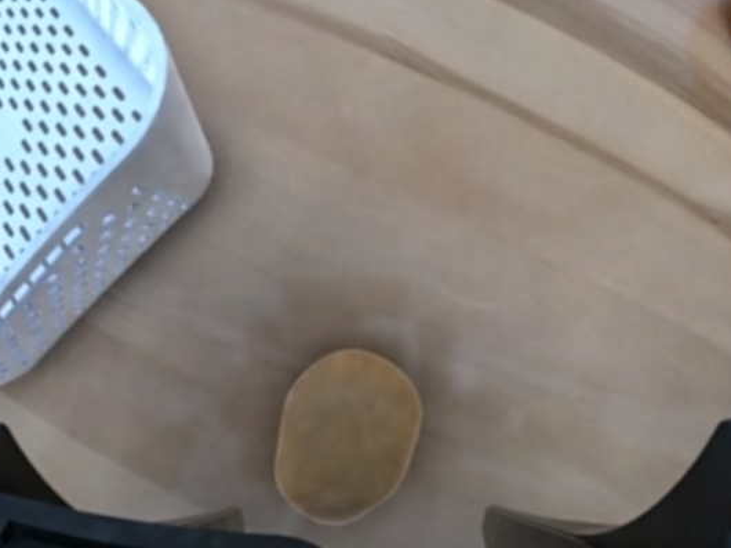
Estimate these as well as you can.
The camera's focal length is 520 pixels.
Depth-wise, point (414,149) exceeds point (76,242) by 7.7 centimetres.
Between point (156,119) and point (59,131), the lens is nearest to point (156,119).
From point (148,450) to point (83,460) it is 3.0 centimetres.
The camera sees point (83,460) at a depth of 18.0 centimetres.
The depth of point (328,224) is 18.6 centimetres.
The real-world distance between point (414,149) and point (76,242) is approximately 12.2 centimetres.
